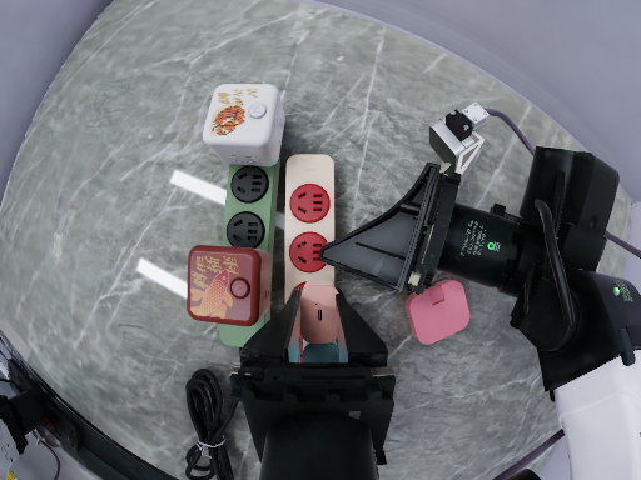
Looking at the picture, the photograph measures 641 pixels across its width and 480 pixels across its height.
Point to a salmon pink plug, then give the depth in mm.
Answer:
(316, 323), 193 mm

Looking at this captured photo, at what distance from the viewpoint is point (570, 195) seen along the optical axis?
0.429ft

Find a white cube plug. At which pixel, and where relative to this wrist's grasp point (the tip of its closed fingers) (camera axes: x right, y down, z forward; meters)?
(228, 131), offset (-0.070, -0.134, -0.015)

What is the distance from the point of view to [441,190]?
0.19 metres

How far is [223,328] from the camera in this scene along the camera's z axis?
9.74 inches

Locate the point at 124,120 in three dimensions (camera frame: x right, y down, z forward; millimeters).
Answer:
(-260, -159, 287)

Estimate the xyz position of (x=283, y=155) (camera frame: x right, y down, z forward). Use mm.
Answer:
(-39, -90, 288)

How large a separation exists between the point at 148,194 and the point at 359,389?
0.981 feet

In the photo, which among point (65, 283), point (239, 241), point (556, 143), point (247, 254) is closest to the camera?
point (247, 254)

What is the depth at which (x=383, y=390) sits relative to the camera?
0.12 metres

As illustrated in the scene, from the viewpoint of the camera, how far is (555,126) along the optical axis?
303mm

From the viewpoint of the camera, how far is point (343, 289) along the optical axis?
28.2cm

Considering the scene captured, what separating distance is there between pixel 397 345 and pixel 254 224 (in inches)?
7.61

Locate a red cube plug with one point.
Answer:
(241, 280)

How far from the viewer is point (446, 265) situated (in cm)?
19.3

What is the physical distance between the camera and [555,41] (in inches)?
8.18

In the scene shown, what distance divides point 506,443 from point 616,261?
1.173 feet

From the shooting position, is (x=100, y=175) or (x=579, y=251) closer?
(x=579, y=251)

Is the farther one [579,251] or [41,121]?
[41,121]

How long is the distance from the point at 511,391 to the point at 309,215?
35.0cm
